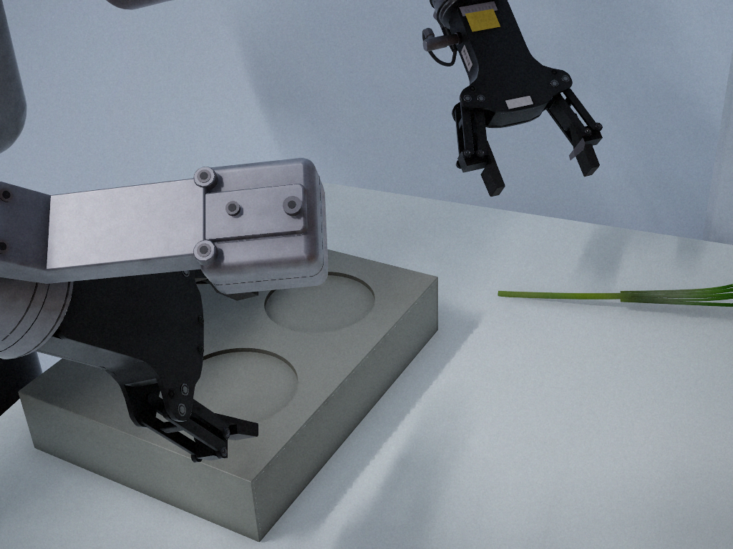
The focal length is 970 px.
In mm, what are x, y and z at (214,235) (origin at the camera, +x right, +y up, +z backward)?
(-54, 14, -342)

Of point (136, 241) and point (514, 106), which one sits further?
point (514, 106)

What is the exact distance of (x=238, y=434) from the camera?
0.50 metres

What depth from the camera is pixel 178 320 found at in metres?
0.47

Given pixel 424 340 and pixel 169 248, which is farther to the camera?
pixel 424 340

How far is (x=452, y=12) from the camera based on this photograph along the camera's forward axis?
0.74 metres

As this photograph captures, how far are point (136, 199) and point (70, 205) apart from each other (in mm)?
25

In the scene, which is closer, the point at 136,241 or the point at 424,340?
the point at 136,241

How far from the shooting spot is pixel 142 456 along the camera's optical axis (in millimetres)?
580

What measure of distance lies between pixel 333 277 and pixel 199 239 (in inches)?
15.14

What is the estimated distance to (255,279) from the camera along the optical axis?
349 mm

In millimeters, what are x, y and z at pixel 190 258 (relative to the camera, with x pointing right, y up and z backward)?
(-62, 6, -343)

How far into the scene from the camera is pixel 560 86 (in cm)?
71.8

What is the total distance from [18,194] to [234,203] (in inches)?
3.07

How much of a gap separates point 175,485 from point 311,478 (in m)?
0.08

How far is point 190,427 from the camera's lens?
0.47 meters

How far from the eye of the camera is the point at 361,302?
693mm
